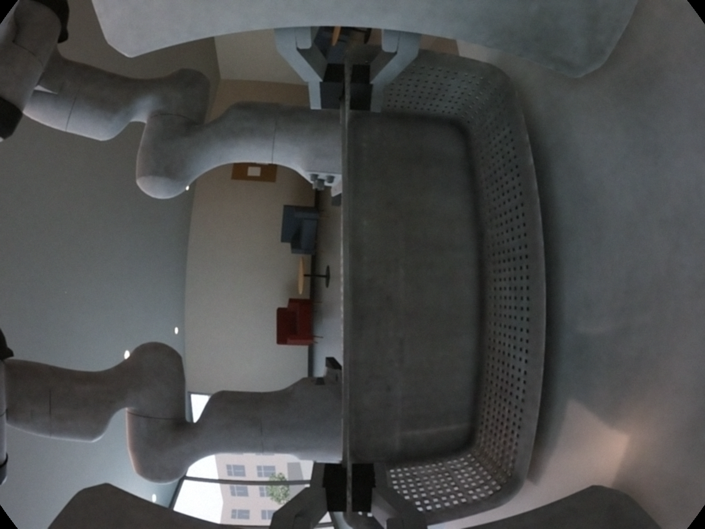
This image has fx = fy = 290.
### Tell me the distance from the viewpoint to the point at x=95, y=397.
It's 11 inches away.

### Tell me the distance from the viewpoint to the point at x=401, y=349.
It's 7 inches away.

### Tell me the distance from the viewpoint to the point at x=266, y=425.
It's 15 inches away.

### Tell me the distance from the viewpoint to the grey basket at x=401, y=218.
It's 7 inches away.

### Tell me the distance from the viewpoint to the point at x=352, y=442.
It's 6 inches away.

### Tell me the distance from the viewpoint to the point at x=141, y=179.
It's 15 inches away.

